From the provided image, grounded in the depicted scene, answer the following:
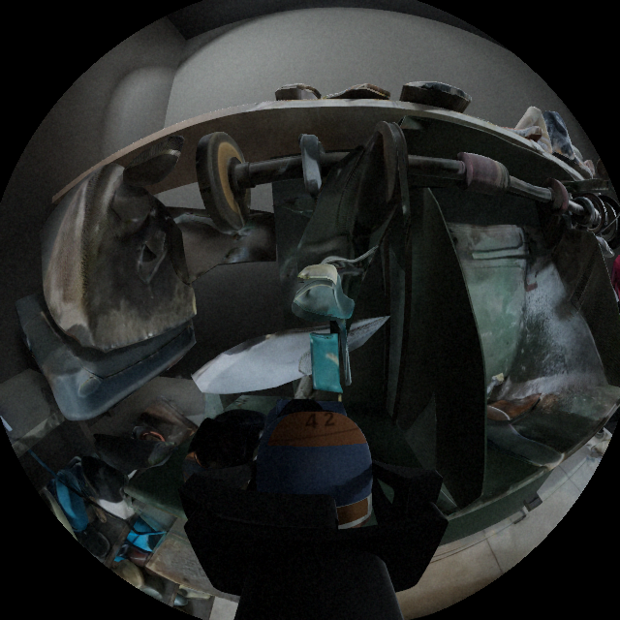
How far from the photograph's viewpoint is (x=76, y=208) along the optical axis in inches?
5.79

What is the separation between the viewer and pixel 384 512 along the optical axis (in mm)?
98

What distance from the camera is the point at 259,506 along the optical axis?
0.221ft

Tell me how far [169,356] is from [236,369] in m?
0.24

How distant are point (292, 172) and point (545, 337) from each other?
0.72m

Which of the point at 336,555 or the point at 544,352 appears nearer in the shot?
the point at 336,555

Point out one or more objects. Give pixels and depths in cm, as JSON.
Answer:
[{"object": "white pointed slab", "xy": [290, 362], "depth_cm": 49.0}, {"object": "main shaft", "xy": [269, 171], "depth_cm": 29.7}]

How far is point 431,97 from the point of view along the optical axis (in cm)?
23.9

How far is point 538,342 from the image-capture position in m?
0.38

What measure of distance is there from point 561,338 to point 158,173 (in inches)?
34.73

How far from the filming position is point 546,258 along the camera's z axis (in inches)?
15.61

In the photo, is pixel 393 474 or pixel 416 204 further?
pixel 416 204

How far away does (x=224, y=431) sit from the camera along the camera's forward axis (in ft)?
0.84

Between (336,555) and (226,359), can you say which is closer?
(336,555)

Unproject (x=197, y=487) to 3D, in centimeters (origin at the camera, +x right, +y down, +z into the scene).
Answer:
(-5.1, 8.1, 7.1)

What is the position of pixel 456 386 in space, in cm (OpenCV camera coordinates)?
(16.8, 8.7, 21.0)

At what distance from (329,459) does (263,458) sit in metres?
0.04

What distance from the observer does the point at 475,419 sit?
0.546ft
